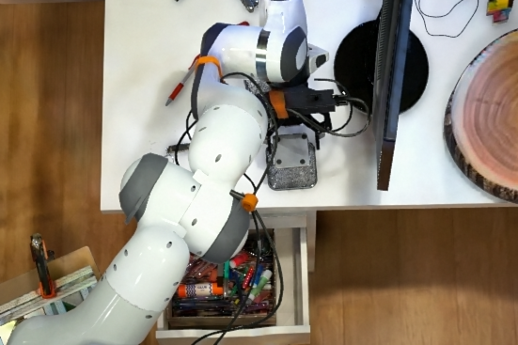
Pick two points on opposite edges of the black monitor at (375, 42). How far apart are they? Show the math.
Real size ≈ 16.3 cm
Edge pixels: (340, 43), (421, 41)
Size in pixels = √((421 − 340)² + (43 − 41)²) = 81 px
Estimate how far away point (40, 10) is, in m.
3.841
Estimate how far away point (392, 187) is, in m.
2.947
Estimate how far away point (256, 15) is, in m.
3.054
